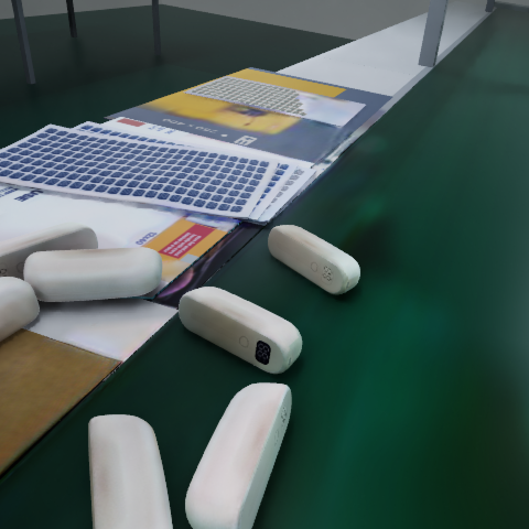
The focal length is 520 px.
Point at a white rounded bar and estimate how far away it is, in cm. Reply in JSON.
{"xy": [234, 476], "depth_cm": 28.7}
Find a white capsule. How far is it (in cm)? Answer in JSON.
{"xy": [126, 470], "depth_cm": 28.4}
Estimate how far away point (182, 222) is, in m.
0.58
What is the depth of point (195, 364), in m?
0.41
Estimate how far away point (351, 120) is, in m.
1.00
